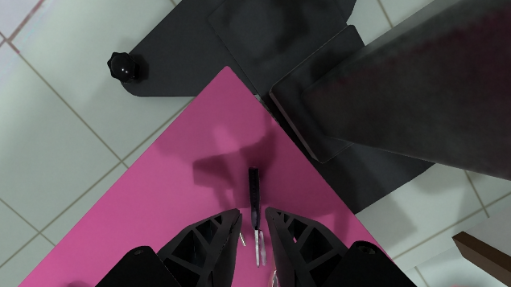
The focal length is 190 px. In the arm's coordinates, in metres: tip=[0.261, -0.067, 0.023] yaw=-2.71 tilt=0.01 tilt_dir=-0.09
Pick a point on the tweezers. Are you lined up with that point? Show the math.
Tweezers: pixel (272, 278)
Going straight down, the gripper lands at: (253, 205)
Offset right in the image ≈ 0.013 m
Offset up in the image ≈ -0.063 m
Image right, in the arm's axes = (cos(yaw), sin(yaw)) = (cos(-2.71), sin(-2.71)) = (-0.908, -0.418)
Image up, in the arm's axes = (-sin(yaw), cos(yaw)) = (0.418, -0.908)
Move = offset right · image right + offset up · image up = 0.013 · (-0.908, -0.418) + (-0.063) · (0.418, -0.908) = (-0.038, 0.052) m
Target = tip + move = (0.261, -0.067) + (-0.038, 0.052) = (0.223, -0.015) m
Distance to move = √((-0.038)² + 0.052²) = 0.064 m
Lined up (within 0.02 m)? 0.064 ≥ 0.02, so no
